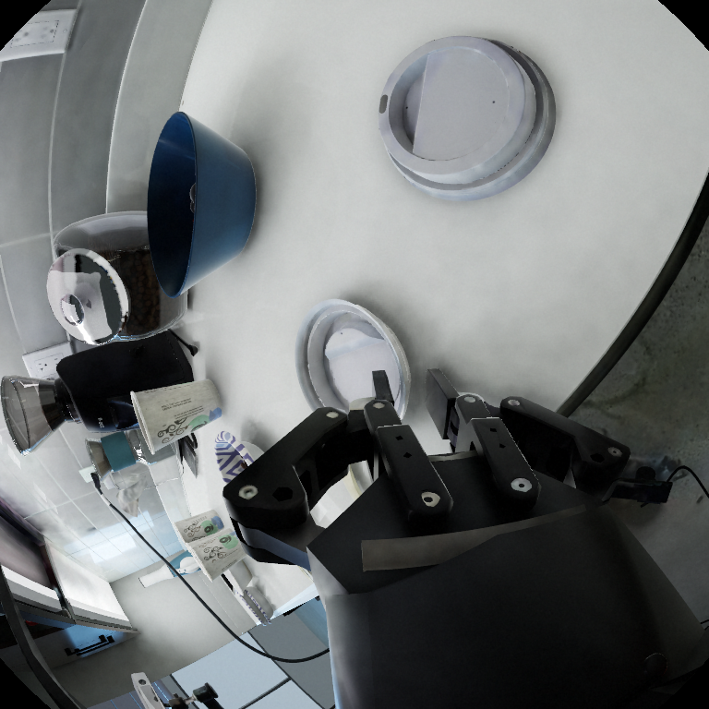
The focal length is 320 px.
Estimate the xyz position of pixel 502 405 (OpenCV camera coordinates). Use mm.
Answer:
(60, 21, 120)

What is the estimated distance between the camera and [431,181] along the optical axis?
13.6 cm

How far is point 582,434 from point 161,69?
0.602 metres

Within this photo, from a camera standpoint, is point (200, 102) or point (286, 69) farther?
point (200, 102)

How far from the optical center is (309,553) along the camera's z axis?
0.212 feet

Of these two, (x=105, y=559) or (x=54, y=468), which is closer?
(x=54, y=468)

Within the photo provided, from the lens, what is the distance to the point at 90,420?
37.0cm

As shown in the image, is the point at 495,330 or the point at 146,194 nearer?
the point at 495,330

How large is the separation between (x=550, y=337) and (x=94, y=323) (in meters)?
0.438

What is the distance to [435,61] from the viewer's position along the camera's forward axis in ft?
0.334

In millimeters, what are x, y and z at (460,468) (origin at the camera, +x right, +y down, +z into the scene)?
(32, 35, 90)

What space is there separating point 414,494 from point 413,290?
0.392 ft

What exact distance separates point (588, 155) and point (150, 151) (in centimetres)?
54.9

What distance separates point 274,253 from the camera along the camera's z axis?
24.6cm

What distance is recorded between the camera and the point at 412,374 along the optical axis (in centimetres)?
18.3

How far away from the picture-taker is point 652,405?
665 millimetres

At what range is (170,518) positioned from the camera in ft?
3.631
